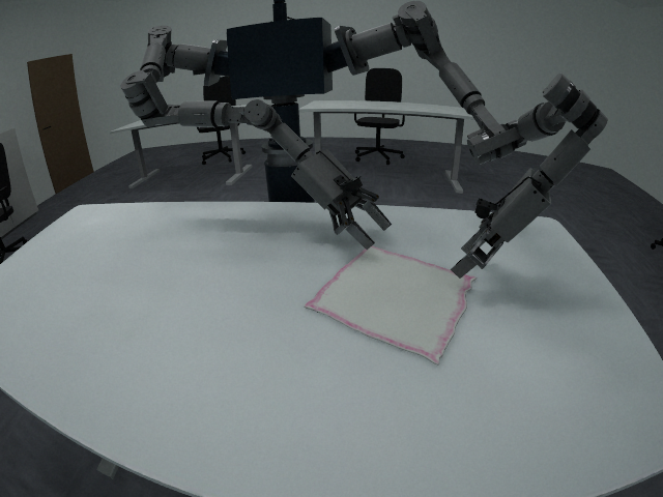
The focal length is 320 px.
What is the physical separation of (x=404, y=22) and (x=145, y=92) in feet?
2.030

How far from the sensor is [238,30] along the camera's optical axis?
71.4cm

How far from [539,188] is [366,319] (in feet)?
1.054

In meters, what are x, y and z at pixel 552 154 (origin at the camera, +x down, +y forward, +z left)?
(-0.134, 0.367, -0.315)

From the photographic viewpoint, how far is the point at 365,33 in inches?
27.83

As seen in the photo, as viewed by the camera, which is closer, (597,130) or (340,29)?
(597,130)

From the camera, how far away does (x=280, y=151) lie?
2.933 feet

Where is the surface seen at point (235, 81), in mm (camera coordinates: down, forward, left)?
(-475, 796, 272)

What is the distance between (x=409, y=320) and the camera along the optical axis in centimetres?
46.6

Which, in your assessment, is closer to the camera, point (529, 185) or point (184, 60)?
point (529, 185)

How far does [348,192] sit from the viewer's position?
1.953 ft

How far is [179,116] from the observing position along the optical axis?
0.584 meters

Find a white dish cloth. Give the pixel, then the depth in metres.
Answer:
[404, 303], 0.498 metres

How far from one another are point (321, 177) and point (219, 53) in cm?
58.5

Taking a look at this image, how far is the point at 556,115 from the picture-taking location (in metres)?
0.356

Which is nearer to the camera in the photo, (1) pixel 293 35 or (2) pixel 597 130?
(2) pixel 597 130

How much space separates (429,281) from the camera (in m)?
0.545

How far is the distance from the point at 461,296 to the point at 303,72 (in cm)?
67.7
